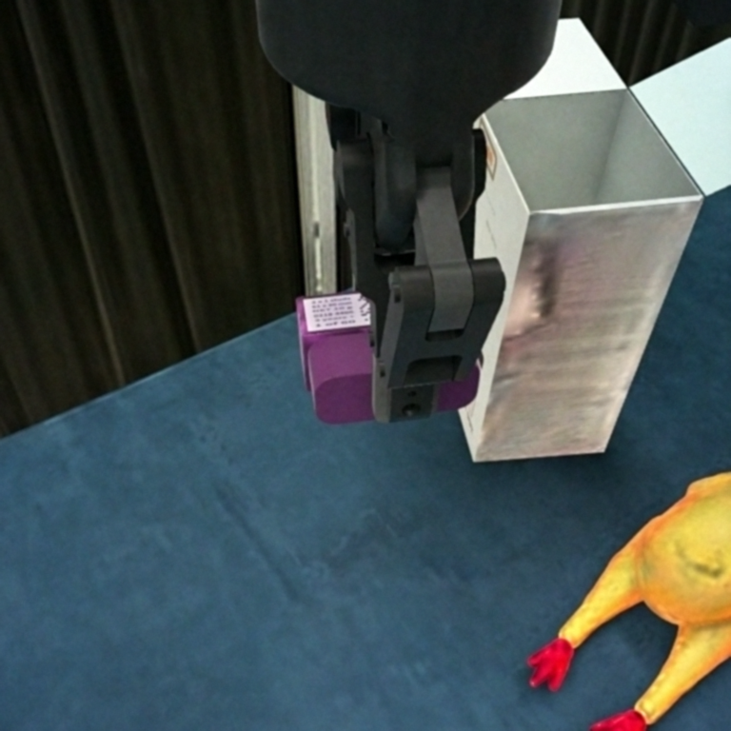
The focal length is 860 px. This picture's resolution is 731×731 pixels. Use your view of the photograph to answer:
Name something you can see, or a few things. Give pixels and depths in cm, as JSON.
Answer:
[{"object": "yellow rubber chicken", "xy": [698, 552], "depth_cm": 44.2}]

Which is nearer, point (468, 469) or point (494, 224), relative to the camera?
point (494, 224)

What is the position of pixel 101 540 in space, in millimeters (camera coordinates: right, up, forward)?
(-158, -104, 514)

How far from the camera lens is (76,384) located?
0.853 meters

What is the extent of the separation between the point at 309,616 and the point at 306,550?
42mm

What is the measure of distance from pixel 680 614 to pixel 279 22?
1.231ft

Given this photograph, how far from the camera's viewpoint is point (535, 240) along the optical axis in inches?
16.30

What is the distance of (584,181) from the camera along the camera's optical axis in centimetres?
52.0

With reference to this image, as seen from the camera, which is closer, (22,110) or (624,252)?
(624,252)

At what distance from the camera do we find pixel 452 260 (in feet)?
0.665

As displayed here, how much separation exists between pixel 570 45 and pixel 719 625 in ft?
1.055

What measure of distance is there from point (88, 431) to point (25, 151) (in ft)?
0.832

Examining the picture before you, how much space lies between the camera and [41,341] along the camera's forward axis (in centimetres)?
79.2

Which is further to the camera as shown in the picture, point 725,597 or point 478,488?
point 478,488

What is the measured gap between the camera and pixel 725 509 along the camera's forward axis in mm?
455

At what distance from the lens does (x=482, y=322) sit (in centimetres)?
21.2

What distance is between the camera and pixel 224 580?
0.496m

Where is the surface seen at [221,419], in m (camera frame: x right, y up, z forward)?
(-0.097, -0.036, 0.577)
